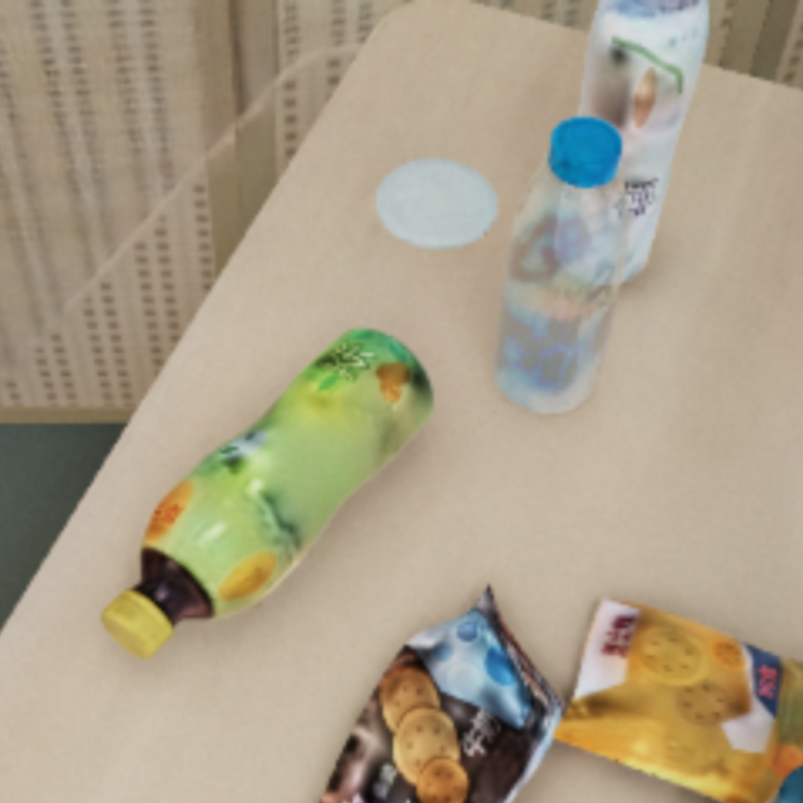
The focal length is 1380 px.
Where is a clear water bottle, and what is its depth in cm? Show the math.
Location: (559, 310)
Endpoints: (504, 275), (617, 296)
Span in pixels = √((617 - 504)² + (296 - 275)²) = 115 px
True span ≈ 5.8 cm
Distance = focal length · true span / span in pixels = 1380 · 5.8 / 115 = 69.6 cm
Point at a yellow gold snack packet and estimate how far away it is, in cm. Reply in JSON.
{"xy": [633, 693], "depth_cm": 65.7}
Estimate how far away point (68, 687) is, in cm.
66.9
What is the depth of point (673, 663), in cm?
66.4
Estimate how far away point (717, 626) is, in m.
0.71
